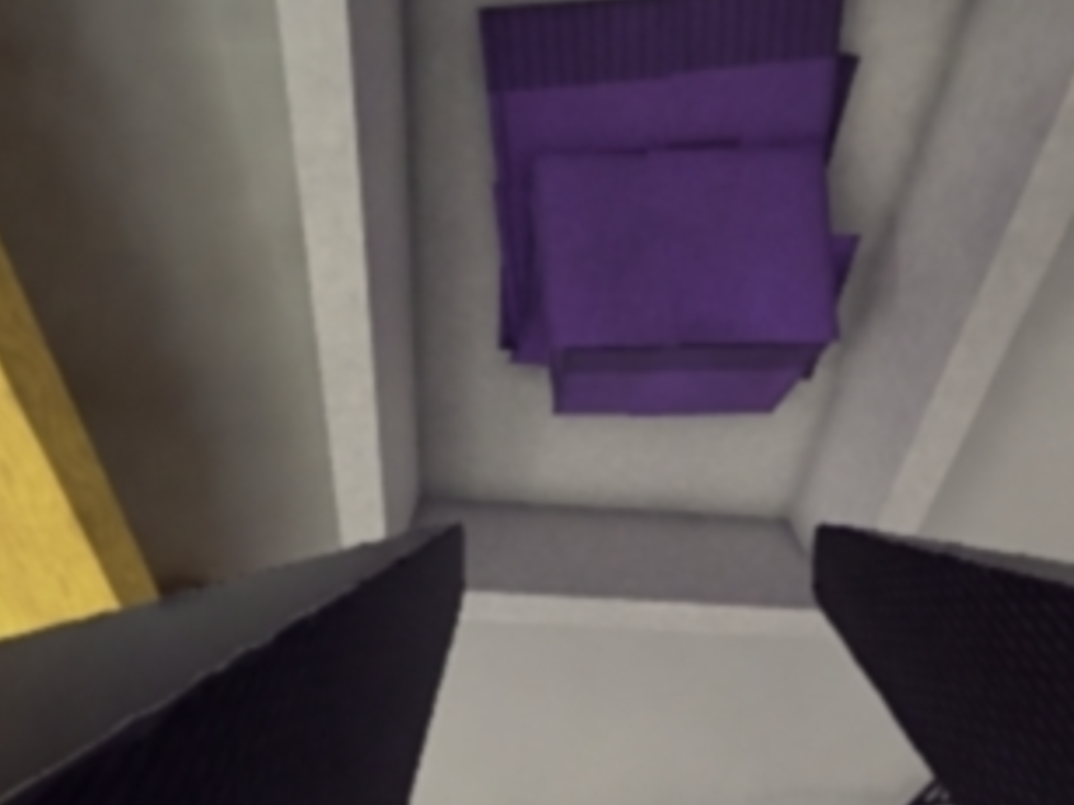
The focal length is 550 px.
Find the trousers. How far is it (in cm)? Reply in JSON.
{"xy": [603, 218], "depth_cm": 24.1}
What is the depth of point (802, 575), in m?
0.317
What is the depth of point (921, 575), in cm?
6.4
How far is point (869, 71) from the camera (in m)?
0.245
